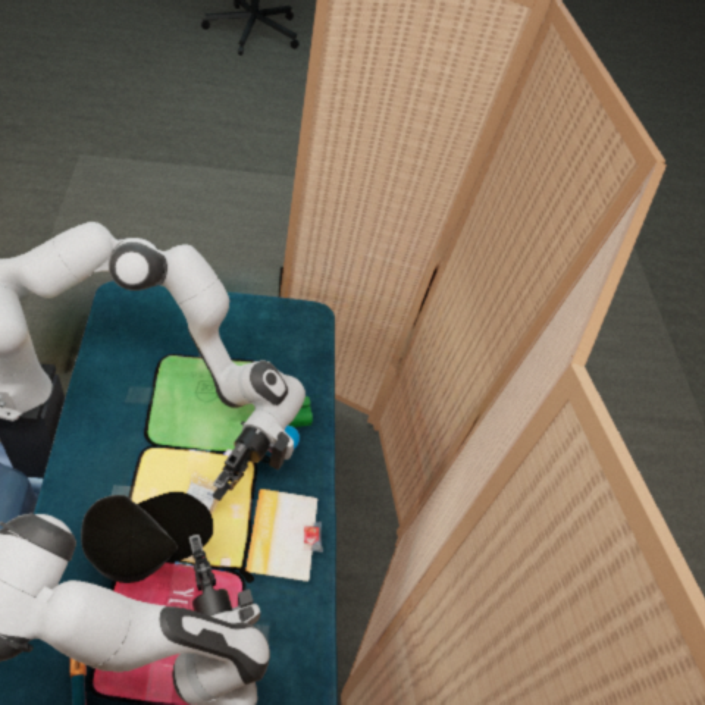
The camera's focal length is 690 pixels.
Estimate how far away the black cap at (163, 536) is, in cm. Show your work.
Real span ≈ 26.6 cm
Edges: (81, 541), (212, 534)
Span in pixels = √((212 − 81)² + (541 − 534)²) = 131 px
Distance = focal length × real span ÷ span in pixels = 690 × 26.6 ÷ 131 = 140.1 cm
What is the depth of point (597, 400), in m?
0.759
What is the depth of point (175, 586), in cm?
153.0
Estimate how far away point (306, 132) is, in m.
1.907
